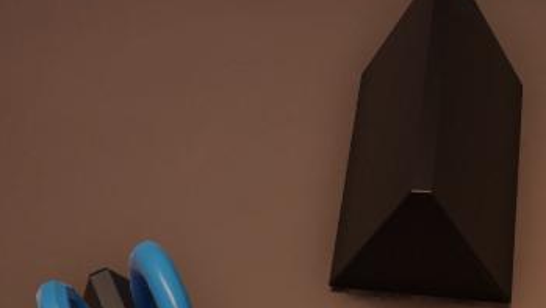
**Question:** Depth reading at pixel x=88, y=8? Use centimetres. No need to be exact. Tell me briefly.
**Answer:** Approximately 26 centimeters.

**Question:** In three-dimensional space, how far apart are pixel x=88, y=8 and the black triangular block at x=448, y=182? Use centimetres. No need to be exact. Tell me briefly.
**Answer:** Straight line: 10 centimeters.

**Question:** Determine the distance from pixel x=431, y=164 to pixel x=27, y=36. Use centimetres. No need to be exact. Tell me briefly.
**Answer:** Straight line: 11 centimeters.

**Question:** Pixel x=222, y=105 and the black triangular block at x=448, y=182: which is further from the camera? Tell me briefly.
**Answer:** Pixel x=222, y=105.

